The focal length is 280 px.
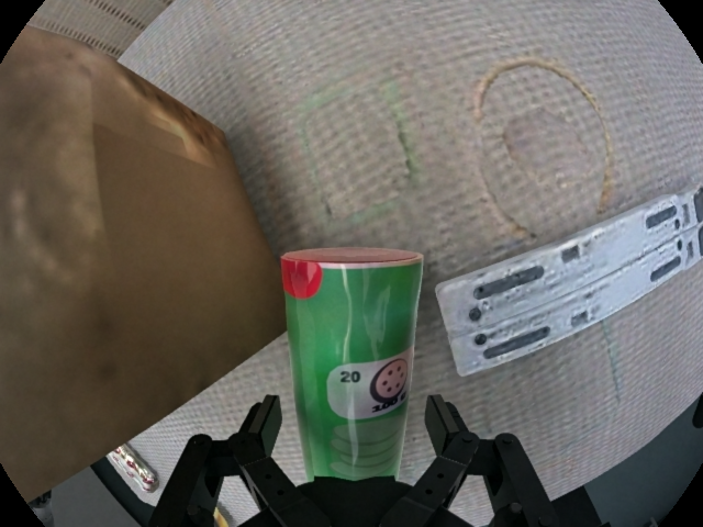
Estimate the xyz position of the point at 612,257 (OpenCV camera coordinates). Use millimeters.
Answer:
(171, -4, 126)

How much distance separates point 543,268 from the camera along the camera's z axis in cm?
13.8

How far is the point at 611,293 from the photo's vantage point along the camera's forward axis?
5.07 inches

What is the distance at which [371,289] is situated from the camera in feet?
0.364

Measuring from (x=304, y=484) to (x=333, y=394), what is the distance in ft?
0.148

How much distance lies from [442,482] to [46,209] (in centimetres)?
15.1

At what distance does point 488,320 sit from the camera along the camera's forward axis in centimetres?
15.0

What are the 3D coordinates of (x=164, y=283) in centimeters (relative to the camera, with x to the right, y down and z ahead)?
(-6.6, 0.7, 8.3)

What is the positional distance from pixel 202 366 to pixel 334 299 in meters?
0.059

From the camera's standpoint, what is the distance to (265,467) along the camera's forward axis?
3.17 inches

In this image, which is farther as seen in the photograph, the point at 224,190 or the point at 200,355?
the point at 224,190

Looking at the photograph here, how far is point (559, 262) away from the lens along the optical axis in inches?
5.35

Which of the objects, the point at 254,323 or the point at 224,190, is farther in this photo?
the point at 224,190

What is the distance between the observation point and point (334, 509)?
68 mm

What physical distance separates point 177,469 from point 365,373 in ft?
0.303

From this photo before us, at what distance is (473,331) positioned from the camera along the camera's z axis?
0.505 feet

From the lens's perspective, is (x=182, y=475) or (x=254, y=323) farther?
(x=254, y=323)

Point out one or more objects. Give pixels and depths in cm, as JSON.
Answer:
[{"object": "white folded laptop stand", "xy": [488, 324], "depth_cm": 15.1}, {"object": "green cylinder", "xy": [346, 301], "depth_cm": 11.0}]
